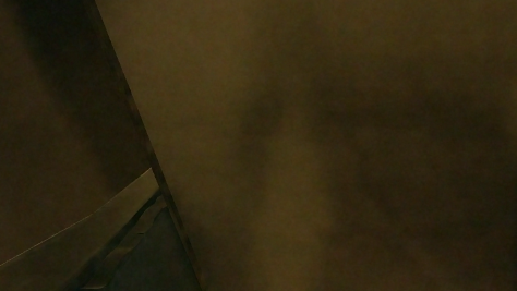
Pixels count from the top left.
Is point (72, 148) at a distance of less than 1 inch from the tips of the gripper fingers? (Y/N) N
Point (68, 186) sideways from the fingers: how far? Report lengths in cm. My estimate is 6 centimetres to the left.
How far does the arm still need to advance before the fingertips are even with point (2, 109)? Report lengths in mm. That'd be 6 millimetres.
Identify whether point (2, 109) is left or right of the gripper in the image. From what I can see, left.
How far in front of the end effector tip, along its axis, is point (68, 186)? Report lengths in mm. 7 millimetres ahead.
